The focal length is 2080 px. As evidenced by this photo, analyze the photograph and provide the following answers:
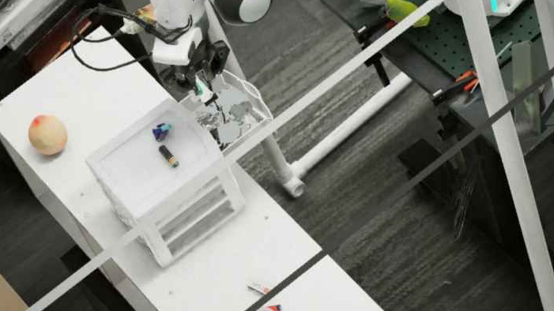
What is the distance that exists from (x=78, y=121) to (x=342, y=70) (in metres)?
1.872

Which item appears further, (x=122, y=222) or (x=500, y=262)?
(x=500, y=262)

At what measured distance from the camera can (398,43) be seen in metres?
4.028

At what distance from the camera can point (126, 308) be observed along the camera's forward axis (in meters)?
4.152

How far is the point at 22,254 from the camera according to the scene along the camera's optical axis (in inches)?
194.63

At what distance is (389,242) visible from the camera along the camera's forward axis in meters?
4.719

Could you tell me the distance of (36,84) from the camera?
161.82 inches

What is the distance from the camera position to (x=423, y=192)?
185.86 inches

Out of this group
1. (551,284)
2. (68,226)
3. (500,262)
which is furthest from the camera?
(500,262)

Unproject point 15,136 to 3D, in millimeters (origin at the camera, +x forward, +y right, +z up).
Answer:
(4049, -509, 36)

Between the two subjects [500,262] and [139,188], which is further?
[500,262]

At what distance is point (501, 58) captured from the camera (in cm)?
394.0

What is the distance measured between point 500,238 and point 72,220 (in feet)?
3.049

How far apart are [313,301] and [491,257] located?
1.031 meters

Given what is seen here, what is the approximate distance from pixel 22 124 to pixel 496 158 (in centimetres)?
96.9

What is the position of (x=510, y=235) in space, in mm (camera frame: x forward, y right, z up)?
(4493, 505, -173)

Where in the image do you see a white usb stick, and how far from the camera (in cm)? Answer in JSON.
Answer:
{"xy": [258, 289], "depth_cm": 371.8}

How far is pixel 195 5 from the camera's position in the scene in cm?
354.1

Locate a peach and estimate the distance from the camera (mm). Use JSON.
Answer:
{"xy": [50, 136], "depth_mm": 3954}
